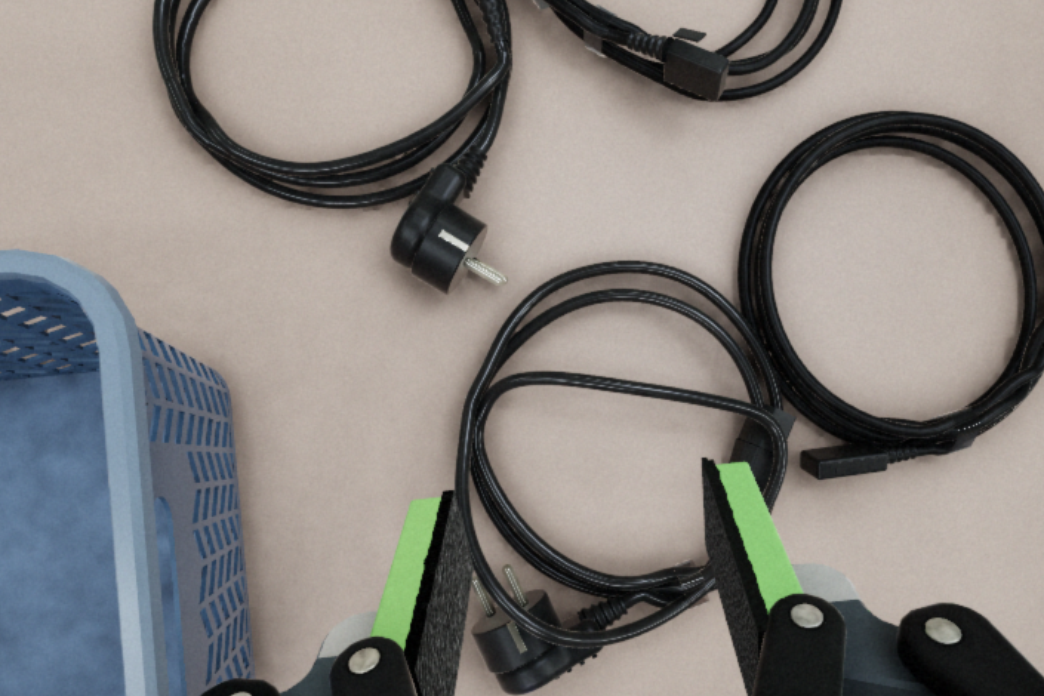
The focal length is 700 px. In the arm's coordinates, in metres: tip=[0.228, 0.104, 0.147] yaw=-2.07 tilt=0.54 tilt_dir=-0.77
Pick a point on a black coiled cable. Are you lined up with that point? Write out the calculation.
Black coiled cable: at (533, 633)
Where the gripper would land: (534, 464)
Offset right in the picture ≈ -0.009 m
Offset up in the picture ≈ -0.062 m
Picture right, in the arm's axes = (cos(yaw), sin(yaw)) = (cos(-2.07), sin(-2.07)) = (-0.479, -0.878)
Picture up, in the arm's axes = (-sin(yaw), cos(yaw)) = (0.878, -0.479)
Move = offset right · picture right + offset up · picture up = -0.009 · (-0.479, -0.878) + (-0.062) · (0.878, -0.479) = (-0.050, 0.038) m
Target = tip + move = (0.228, 0.104) + (-0.050, 0.038) = (0.178, 0.142) m
Distance to move = √((-0.050)² + 0.038²) = 0.063 m
Lined up (within 0.02 m)? 0.063 ≥ 0.02, so no
